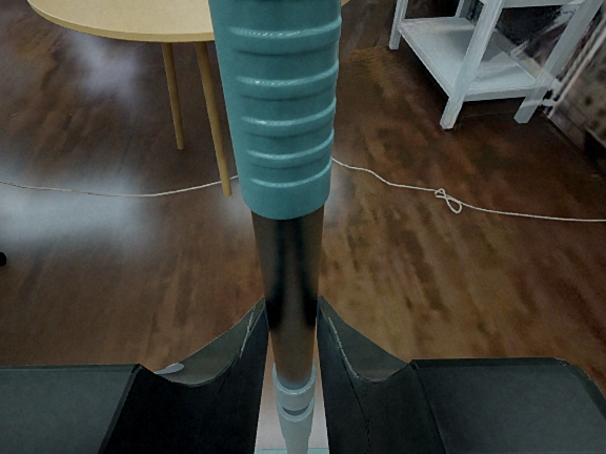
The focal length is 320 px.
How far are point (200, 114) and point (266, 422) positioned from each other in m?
1.56

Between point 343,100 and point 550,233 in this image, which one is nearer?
point 550,233

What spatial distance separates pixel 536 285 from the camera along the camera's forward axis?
3.790 feet

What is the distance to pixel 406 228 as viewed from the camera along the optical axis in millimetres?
1319

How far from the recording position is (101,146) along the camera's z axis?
5.423 ft

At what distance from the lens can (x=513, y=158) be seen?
1.58 meters

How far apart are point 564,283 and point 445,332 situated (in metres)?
0.52

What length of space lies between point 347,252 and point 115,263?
880 millimetres

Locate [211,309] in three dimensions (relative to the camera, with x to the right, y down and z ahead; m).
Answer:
(-0.310, 0.283, 1.118)

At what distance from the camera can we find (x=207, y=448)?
6.1cm

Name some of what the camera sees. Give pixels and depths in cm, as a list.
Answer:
- mop [285,148]: 6.8 cm

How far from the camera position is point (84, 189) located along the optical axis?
147.1 centimetres

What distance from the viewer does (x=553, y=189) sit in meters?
1.44

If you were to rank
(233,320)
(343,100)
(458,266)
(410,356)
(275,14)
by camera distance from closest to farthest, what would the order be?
1. (275,14)
2. (410,356)
3. (233,320)
4. (458,266)
5. (343,100)

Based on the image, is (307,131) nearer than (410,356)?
Yes

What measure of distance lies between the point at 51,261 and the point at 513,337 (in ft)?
5.48

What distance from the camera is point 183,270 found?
47.75 inches

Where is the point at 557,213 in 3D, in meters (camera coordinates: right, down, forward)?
(1.096, -0.057, 1.358)
